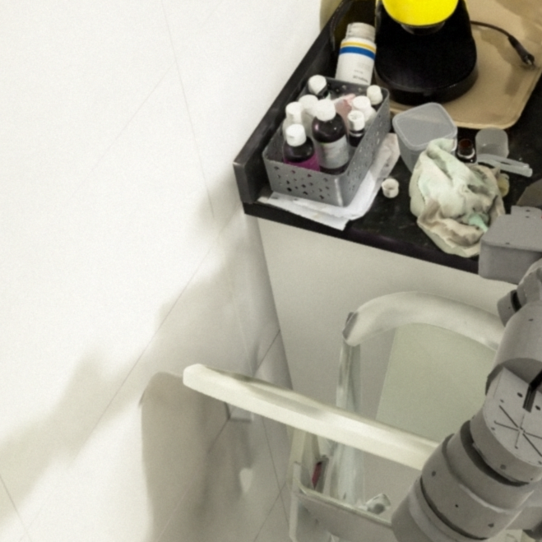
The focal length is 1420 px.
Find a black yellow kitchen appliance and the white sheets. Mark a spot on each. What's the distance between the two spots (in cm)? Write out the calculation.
Black yellow kitchen appliance: at (431, 56), depth ≈ 227.8 cm
White sheets: at (330, 220), depth ≈ 209.1 cm
Offset in the image plane ≈ 30.4 cm
Depth offset = 227.8 − 209.1 = 18.7 cm
Distance = √(offset in the image plane² + depth offset²) = √(30.4² + 18.7²) = 35.7 cm
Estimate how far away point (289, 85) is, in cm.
220.1
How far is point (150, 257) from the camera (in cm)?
192.3
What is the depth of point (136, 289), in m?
1.909
